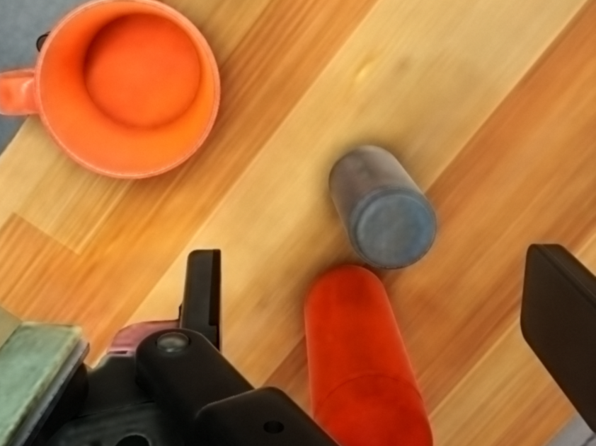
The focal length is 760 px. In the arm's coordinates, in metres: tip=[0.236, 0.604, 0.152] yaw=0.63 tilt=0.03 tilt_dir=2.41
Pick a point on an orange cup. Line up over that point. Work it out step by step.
Orange cup: at (88, 72)
Spot straight below the gripper: (315, 146)
Error right in the picture ≈ -0.083 m
Error up in the picture ≈ 0.030 m
Picture right, in the arm's axes = (cos(yaw), sin(yaw)) = (cos(0.63), sin(0.63)) = (0.808, 0.589)
Picture up, in the arm's axes = (-sin(yaw), cos(yaw)) = (-0.589, 0.808)
Move = error right × picture right + error up × picture up = -0.083 × (0.808, 0.589) + 0.030 × (-0.589, 0.808) = (-0.085, -0.025) m
Target = tip + move = (0.236, 0.604) + (-0.085, -0.025) = (0.151, 0.579) m
Length of the move = √((-0.085)² + (-0.025)²) = 0.089 m
Lined up before the move (within 0.02 m)? 0.089 ≥ 0.02, so no
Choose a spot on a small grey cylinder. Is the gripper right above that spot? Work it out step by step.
Small grey cylinder: at (397, 210)
Spot straight below the gripper: (315, 146)
Error right in the picture ≈ 0.019 m
Error up in the picture ≈ -0.006 m
Picture right, in the arm's axes = (cos(yaw), sin(yaw)) = (cos(0.63), sin(0.63)) = (0.808, 0.589)
Picture up, in the arm's axes = (-sin(yaw), cos(yaw)) = (-0.589, 0.808)
Move = error right × picture right + error up × picture up = 0.019 × (0.808, 0.589) + (-0.006) × (-0.589, 0.808) = (0.019, 0.006) m
Target = tip + move = (0.236, 0.604) + (0.019, 0.006) = (0.255, 0.610) m
Length of the move = √(0.019² + 0.006²) = 0.01992 m
Lined up (within 0.02 m)? 0.01992 < 0.02, so yes
